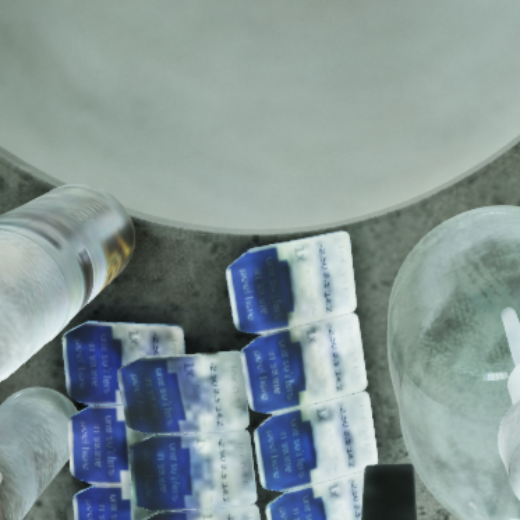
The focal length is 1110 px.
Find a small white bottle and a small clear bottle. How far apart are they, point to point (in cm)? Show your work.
Small white bottle: pixel (88, 248), depth ≈ 32.6 cm
Small clear bottle: pixel (27, 460), depth ≈ 34.4 cm
Offset across the image ≈ 6.9 cm
Depth offset = 34.4 − 32.6 = 1.8 cm
Straight-line distance = √(offset across the image² + depth offset²) = √(6.9² + 1.8²) = 7.1 cm
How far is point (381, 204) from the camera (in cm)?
41.4
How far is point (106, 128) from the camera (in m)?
0.46
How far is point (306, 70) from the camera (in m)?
0.47
